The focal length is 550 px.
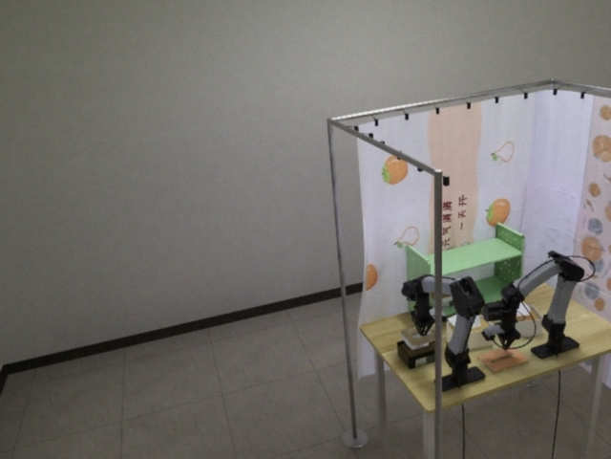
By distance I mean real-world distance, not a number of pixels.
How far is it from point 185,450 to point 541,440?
1.88m

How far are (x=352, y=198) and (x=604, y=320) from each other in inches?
77.45

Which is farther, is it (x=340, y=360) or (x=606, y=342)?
(x=340, y=360)

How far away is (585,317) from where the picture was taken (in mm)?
2499

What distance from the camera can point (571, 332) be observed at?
7.917ft

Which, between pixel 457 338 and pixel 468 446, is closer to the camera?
pixel 457 338

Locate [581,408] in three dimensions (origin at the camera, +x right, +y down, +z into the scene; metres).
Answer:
(1.503, 0.973, 2.991)

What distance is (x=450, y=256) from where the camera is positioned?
8.460 ft

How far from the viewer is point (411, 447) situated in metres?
2.86

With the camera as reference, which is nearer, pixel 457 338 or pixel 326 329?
pixel 457 338

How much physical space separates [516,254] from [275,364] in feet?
5.78

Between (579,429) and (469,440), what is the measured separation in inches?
22.49

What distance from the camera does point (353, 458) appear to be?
283.2 cm

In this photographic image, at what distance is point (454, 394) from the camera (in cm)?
212.9

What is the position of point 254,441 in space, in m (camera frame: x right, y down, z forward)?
(-0.279, 1.156, 3.008)

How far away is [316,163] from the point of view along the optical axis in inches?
151.99

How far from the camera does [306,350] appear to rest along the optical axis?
3.72 metres
